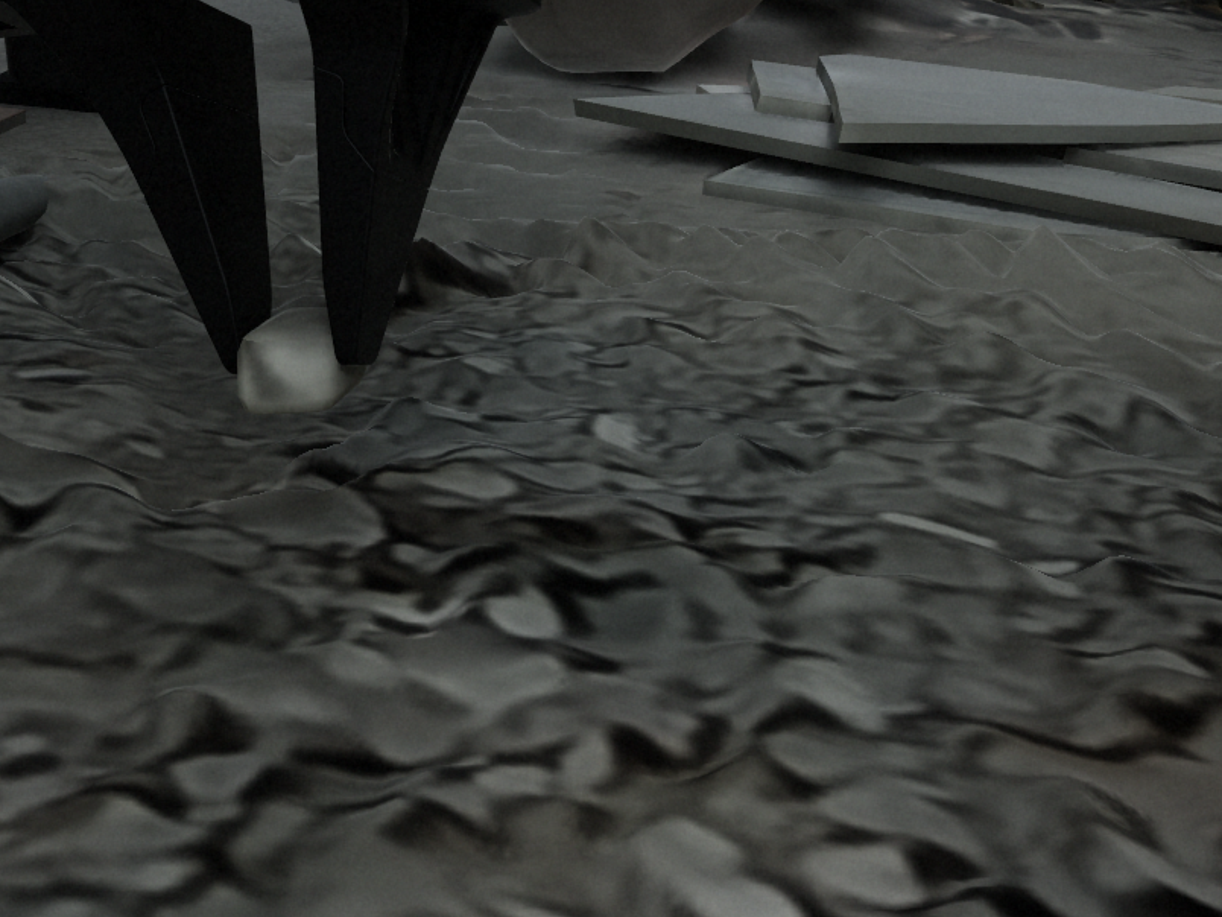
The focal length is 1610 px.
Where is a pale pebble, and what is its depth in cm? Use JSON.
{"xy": [271, 379], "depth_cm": 29.1}
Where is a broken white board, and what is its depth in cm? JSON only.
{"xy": [1081, 110], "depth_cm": 78.9}
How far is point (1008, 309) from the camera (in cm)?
53.5
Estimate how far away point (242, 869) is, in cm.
25.4
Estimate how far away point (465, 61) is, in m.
0.31
